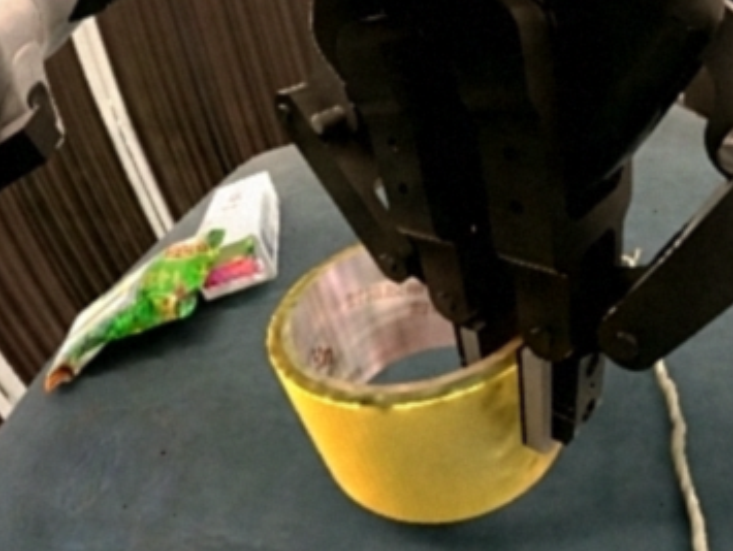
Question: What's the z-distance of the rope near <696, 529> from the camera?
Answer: Approximately 11.8 centimetres.

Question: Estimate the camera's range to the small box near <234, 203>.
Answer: Approximately 45.1 centimetres.

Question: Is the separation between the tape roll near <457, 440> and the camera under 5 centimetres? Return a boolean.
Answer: False

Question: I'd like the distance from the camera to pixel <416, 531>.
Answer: Approximately 16.2 centimetres.

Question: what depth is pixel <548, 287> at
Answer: Approximately 8.1 centimetres.

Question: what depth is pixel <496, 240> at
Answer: Approximately 7.8 centimetres.

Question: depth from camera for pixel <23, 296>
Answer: Approximately 69.2 centimetres.

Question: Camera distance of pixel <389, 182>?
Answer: Approximately 9.3 centimetres.

